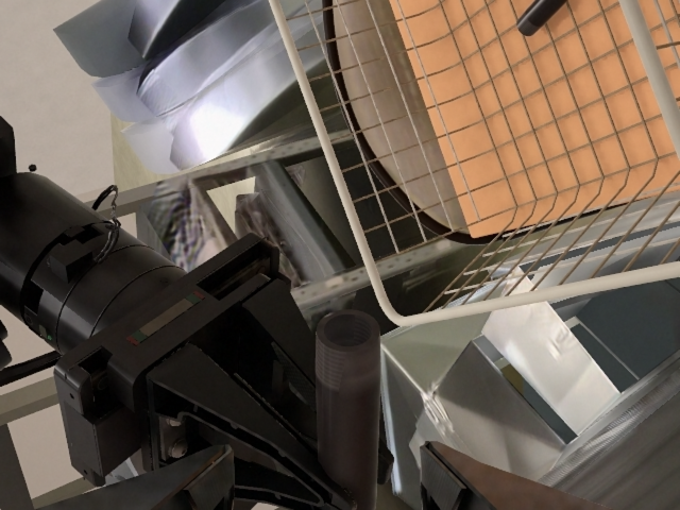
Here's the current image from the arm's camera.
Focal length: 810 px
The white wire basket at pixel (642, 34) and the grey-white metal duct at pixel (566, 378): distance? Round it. 50 centimetres
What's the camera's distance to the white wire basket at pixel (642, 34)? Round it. 46 centimetres
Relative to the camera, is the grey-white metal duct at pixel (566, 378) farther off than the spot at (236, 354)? yes
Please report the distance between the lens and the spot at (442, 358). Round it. 119 centimetres
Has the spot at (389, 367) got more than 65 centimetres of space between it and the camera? yes
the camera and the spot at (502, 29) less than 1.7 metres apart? yes
